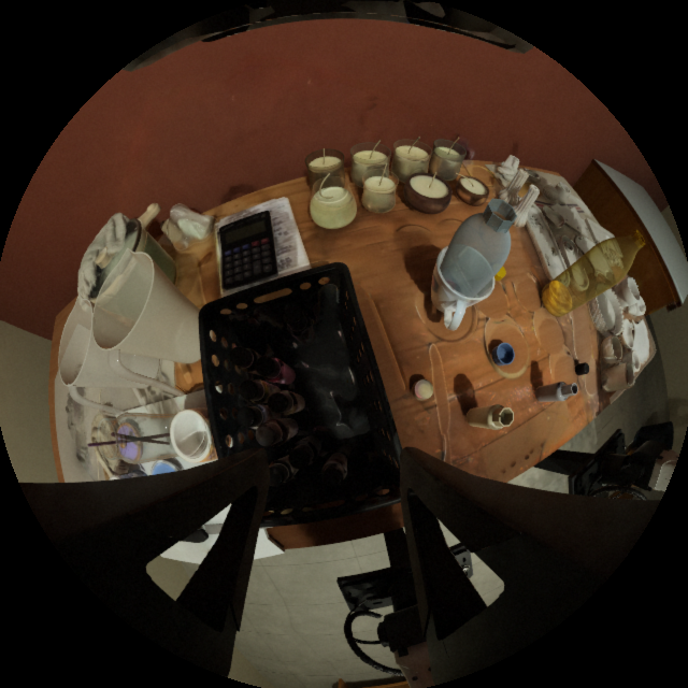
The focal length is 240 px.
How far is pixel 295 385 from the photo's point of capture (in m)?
0.332

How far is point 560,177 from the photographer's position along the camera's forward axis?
455mm

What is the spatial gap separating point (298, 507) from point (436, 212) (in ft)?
1.641

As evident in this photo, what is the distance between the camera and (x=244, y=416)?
23.4cm

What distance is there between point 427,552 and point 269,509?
241mm

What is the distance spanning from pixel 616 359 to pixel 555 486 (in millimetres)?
1266

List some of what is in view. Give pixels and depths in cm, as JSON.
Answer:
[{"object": "yellow bottle", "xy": [581, 286], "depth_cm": 24.2}, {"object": "calculator", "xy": [239, 240], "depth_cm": 37.6}]

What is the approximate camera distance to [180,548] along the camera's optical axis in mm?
252

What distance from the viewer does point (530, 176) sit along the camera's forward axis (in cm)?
41.8

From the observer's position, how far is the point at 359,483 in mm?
247

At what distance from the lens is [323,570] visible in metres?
0.882

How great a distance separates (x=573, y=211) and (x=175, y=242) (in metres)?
1.029

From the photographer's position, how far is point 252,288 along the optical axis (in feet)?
0.848

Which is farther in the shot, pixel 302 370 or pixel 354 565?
pixel 354 565

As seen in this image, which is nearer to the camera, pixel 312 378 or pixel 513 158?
pixel 312 378

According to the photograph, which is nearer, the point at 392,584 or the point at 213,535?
the point at 392,584

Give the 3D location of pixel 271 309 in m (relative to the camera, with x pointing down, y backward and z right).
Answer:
(-0.044, -0.295, -0.091)

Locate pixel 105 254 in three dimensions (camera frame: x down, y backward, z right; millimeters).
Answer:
(-148, -243, -392)
